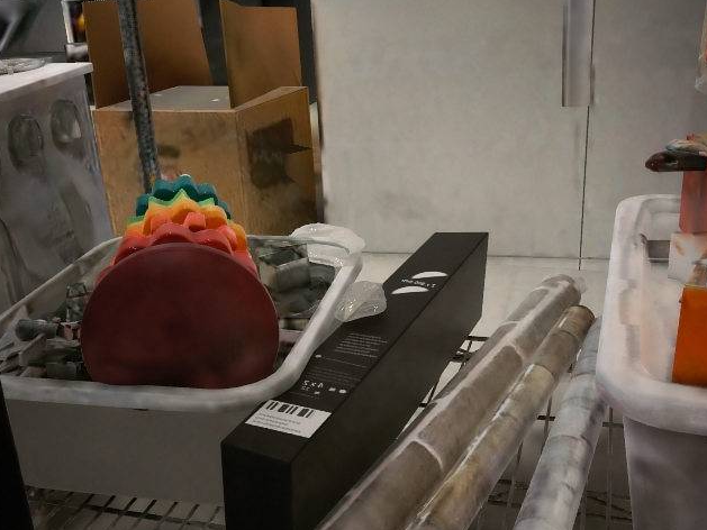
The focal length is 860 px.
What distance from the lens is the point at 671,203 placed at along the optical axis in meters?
0.879

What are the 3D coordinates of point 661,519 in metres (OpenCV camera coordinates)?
(0.205, 0.169, 0.569)

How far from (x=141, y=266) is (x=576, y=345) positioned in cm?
45.5

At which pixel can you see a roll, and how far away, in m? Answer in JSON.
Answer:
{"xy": [550, 363], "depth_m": 0.824}

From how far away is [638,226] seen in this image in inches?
31.79

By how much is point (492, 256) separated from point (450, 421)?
34.89 inches

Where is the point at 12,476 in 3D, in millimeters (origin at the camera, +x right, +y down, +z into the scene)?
(-62, 39, 156)

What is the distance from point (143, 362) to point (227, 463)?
0.356ft

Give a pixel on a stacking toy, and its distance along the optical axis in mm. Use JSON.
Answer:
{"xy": [178, 301], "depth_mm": 646}

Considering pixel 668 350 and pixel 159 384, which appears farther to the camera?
pixel 159 384

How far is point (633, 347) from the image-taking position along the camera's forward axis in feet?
1.888

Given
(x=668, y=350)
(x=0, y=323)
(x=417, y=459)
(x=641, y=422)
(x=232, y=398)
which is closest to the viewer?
(x=641, y=422)

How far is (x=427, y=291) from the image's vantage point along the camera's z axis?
0.836m

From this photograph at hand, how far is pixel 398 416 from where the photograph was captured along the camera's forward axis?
0.791 metres

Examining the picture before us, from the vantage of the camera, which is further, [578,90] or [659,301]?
[659,301]

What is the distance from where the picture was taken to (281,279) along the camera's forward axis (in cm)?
85.3

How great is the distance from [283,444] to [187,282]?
14.3cm

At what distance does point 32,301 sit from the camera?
833 millimetres

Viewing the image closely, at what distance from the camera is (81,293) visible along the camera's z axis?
80.8 cm
